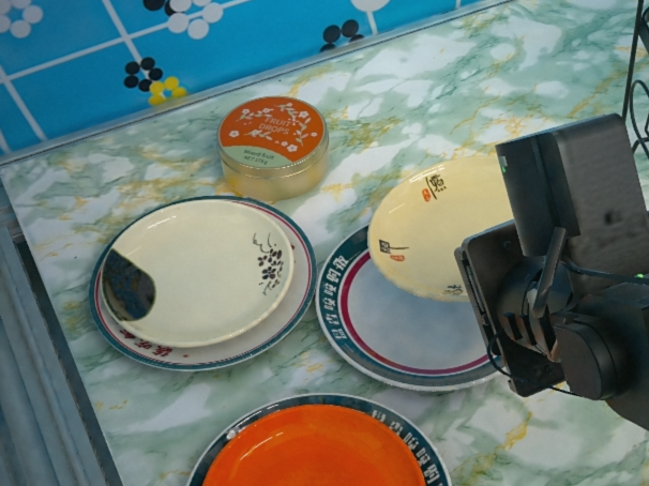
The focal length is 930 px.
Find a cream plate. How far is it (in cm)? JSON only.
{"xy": [159, 293], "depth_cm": 73.6}
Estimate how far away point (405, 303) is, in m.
0.738
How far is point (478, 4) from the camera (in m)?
1.039
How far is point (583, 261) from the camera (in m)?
0.426
